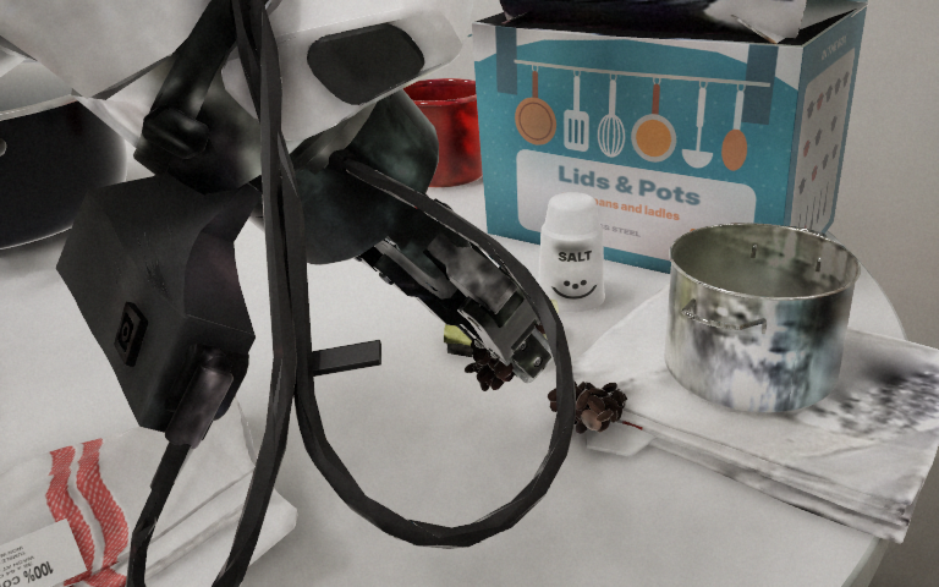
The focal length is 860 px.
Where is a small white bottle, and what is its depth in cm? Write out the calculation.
Location: (580, 225)
Edges: (568, 192), (572, 312)
Apparent span = sqrt((572 - 568)^2 + (312 - 192)^2) = 120 px
Actual span: about 7.8 cm
Depth = focal length * actual span / apparent span = 860 * 7.8 / 120 = 55.9 cm
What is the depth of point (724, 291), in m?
0.408
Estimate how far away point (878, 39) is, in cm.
90.6
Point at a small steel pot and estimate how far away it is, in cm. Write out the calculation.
Location: (739, 327)
Edges: (667, 313), (848, 321)
Apparent span = sqrt((848 - 667)^2 + (321 - 313)^2) = 181 px
Actual span: about 8.7 cm
Depth = focal length * actual span / apparent span = 860 * 8.7 / 181 = 41.3 cm
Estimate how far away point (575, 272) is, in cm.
54.6
